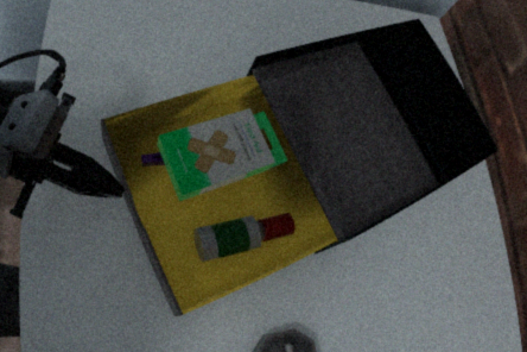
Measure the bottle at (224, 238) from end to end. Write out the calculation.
Physical size: about 6.8 cm
Opposite edges: (196, 246), (264, 229)
Size in pixels = sqrt((264 - 196)^2 + (246 - 229)^2) = 70 px
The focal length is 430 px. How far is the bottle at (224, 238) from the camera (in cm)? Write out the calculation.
Distance = focal length * physical size / size in pixels = 430 * 6.8 / 70 = 41.8 cm
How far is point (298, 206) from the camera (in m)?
0.465
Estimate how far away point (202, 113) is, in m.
0.479
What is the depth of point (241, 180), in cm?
46.0
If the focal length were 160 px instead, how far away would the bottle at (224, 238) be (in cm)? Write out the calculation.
Distance = focal length * physical size / size in pixels = 160 * 6.8 / 70 = 15.5 cm
